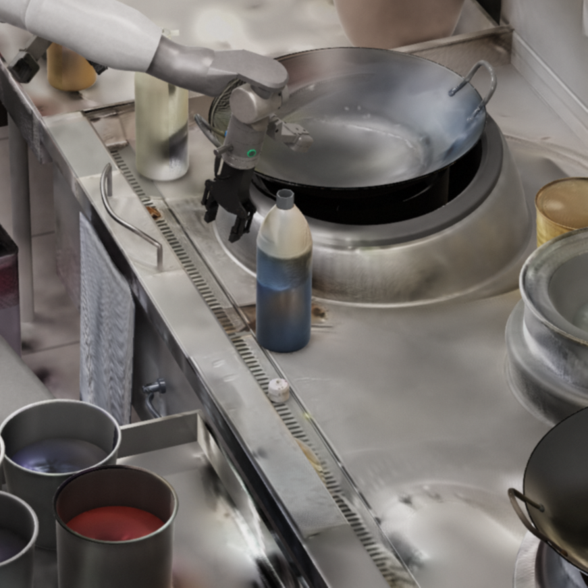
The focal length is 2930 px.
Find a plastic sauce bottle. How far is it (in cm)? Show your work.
Position in the image: (281, 318)
Edge pixels: (256, 270), (311, 271)
Size in the image = √((311 - 256)² + (271 - 270)²) = 55 px
Actual size ≈ 8.6 cm
Distance = focal length × actual size / size in the image = 2930 × 8.6 / 55 = 458.1 cm
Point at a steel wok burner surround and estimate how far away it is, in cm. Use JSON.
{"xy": [396, 279], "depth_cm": 472.6}
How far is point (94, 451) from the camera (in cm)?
427.1
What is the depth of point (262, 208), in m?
4.80
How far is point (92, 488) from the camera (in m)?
4.14
